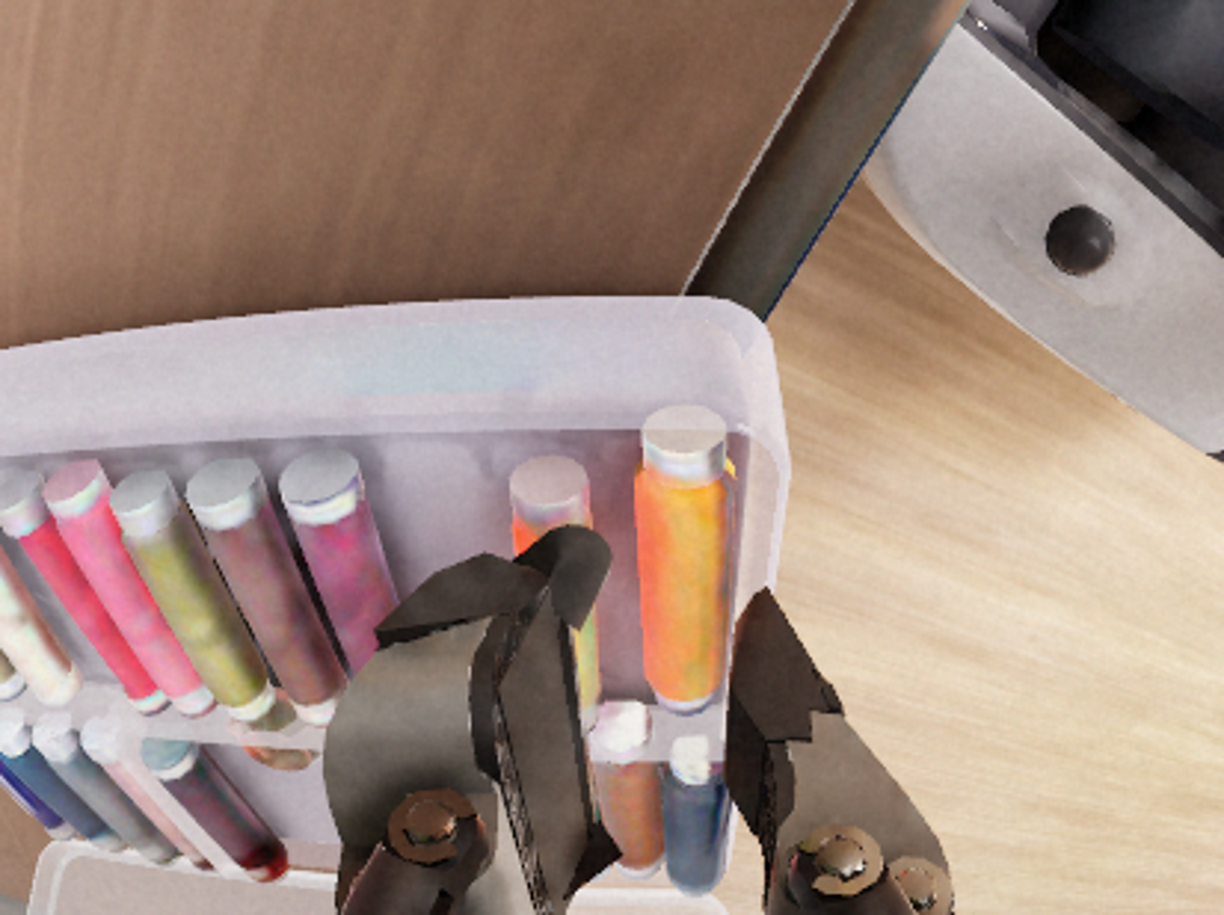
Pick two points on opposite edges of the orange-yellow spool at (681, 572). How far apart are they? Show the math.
Real span ~ 1.5 cm
Edge pixels: (640, 572), (732, 572)
Span in the image = 732 - 640 = 92 px
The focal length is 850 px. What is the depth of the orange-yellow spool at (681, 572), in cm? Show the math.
Distance = focal length * real span / span in the image = 850 * 1.5 / 92 = 13.9 cm
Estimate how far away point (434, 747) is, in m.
0.085
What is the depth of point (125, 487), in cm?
12.7
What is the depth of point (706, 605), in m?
0.137
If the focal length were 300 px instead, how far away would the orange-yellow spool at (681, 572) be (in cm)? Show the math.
Distance = focal length * real span / span in the image = 300 * 1.5 / 92 = 4.9 cm
